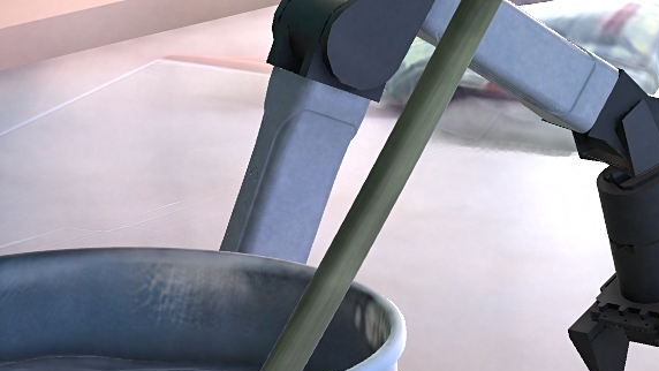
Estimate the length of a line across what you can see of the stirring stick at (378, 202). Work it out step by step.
Physical size ≈ 1.6 cm
Opposite edges: (359, 192), (391, 209)
Size in pixels = sqrt((391 - 359)^2 + (209 - 192)^2) = 36 px
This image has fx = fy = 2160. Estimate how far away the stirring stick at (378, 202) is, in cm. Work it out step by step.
Depth = focal length * physical size / size in pixels = 2160 * 1.6 / 36 = 96.0 cm
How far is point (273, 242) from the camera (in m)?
1.535
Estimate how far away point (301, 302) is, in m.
0.942
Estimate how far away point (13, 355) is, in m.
1.198
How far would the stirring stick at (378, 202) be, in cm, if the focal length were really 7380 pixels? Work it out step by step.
Depth = focal length * physical size / size in pixels = 7380 * 1.6 / 36 = 328.0 cm
